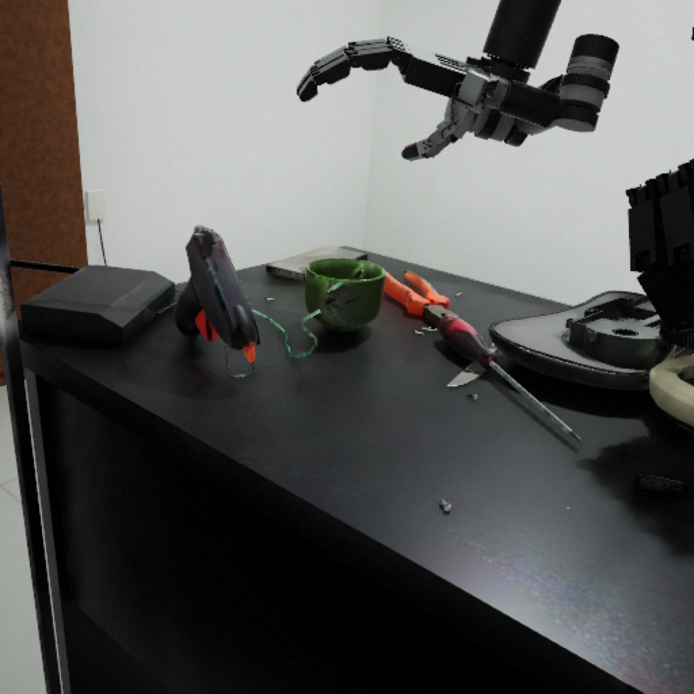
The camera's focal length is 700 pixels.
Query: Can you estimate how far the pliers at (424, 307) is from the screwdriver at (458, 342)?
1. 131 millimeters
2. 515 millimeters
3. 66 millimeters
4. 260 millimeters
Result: 1.
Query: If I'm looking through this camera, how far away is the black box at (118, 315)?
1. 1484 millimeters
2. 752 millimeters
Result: 2.
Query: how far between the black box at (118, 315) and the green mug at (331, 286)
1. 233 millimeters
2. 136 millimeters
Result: 1.
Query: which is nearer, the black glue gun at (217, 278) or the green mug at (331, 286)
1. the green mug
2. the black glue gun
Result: 2.
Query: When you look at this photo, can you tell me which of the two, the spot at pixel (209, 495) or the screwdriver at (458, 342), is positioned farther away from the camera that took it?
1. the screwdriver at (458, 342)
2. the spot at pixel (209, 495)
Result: 1.
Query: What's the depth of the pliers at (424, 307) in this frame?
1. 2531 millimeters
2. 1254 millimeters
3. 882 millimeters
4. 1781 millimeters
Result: 3.
